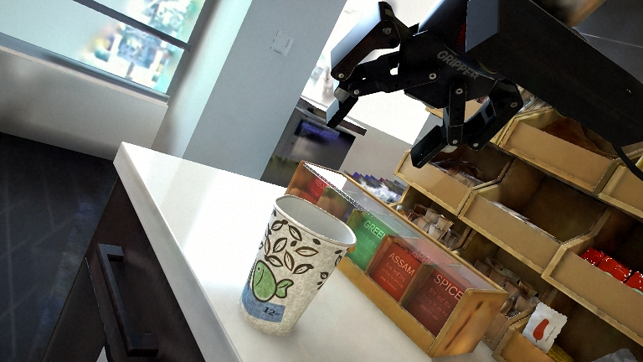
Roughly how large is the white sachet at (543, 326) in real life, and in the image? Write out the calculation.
True size ~ 5.4 cm
Endpoints: (533, 343), (554, 309)
Apparent size = sqrt((554 - 533)**2 + (343 - 309)**2) = 40 px
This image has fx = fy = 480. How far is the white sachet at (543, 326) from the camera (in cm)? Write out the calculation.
Distance = focal length * true size / apparent size = 480 * 5.4 / 40 = 64.8 cm
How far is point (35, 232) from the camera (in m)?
1.965
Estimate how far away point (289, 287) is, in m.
0.437
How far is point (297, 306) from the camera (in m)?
0.449
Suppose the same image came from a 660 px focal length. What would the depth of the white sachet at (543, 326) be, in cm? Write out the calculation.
Distance = focal length * true size / apparent size = 660 * 5.4 / 40 = 89.1 cm
